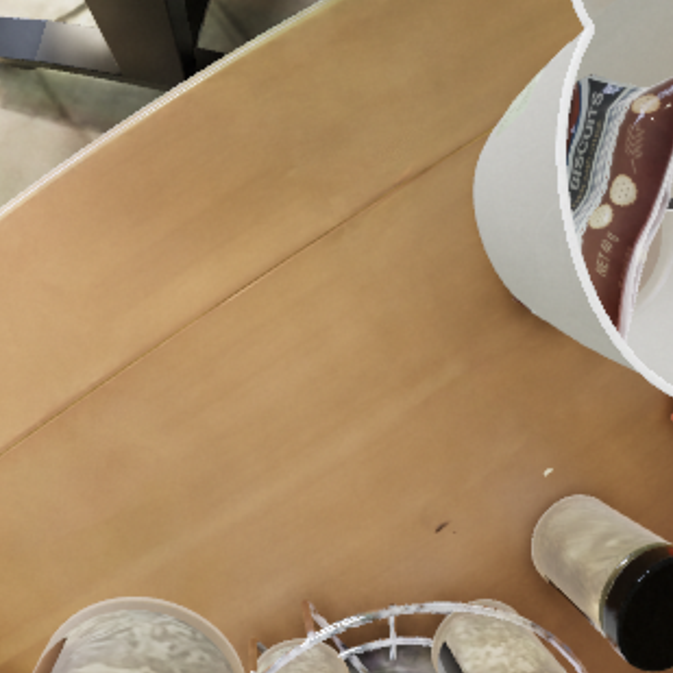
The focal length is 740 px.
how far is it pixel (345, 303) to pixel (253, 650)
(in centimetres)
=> Looks like 14.5 centimeters.
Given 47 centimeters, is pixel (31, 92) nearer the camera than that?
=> No.
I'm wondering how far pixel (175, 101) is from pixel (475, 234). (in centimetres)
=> About 13.5 centimeters.
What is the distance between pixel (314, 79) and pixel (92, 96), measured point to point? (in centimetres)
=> ~96.2 centimeters
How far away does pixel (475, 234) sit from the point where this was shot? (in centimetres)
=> Maybe 30.9 centimeters.
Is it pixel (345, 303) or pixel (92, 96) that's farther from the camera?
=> Pixel (92, 96).
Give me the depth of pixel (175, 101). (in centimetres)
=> Pixel (175, 101) sits about 29.1 centimeters away.
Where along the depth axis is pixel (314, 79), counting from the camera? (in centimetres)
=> Maybe 29.8 centimeters.
